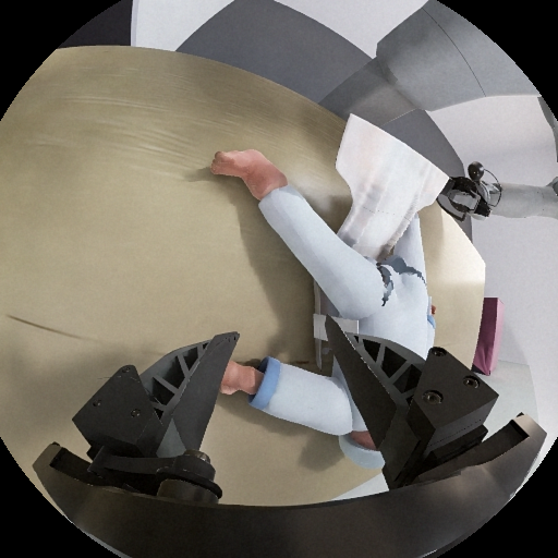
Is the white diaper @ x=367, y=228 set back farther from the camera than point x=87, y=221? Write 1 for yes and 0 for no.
1
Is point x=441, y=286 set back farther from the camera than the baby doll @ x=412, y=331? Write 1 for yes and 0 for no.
1
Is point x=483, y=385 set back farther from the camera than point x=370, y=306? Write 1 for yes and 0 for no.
0
